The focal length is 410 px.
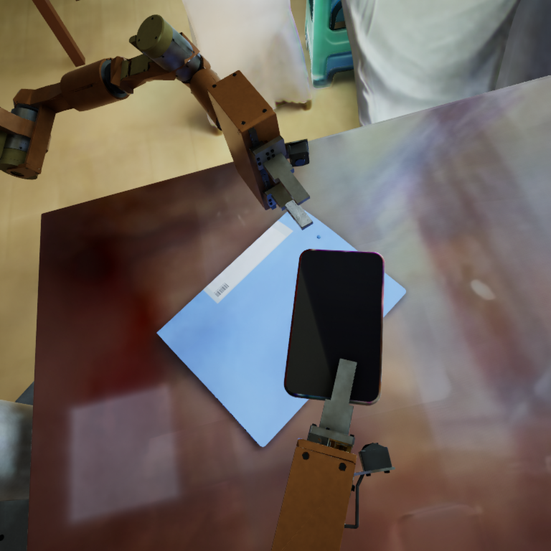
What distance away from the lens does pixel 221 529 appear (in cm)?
53.3

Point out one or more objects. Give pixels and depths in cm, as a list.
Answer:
- green plastic stool [323,34]: 168.5 cm
- smartphone [316,349]: 40.1 cm
- blue plastic stool [329,82]: 187.7 cm

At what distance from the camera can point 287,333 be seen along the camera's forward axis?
2.037ft

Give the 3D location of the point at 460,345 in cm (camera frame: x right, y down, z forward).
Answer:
(26.5, 10.0, 58.9)

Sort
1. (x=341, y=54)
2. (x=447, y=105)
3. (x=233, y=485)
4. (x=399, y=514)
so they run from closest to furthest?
(x=399, y=514)
(x=233, y=485)
(x=447, y=105)
(x=341, y=54)

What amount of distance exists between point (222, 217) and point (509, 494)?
585 millimetres

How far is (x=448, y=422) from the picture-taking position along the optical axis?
0.549 meters

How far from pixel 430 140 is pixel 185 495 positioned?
704 mm

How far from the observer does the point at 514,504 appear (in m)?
0.501

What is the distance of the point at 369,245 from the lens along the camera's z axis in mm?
676

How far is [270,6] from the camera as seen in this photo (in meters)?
1.422

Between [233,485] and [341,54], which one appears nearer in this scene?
[233,485]

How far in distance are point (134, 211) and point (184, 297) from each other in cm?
21.5

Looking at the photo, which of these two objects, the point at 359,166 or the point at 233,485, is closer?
the point at 233,485

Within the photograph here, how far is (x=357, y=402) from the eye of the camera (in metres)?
0.374

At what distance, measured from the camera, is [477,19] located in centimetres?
100.0

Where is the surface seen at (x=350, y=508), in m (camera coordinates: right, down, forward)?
(0.096, 0.297, 0.523)

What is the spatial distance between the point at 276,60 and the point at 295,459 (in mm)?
1669
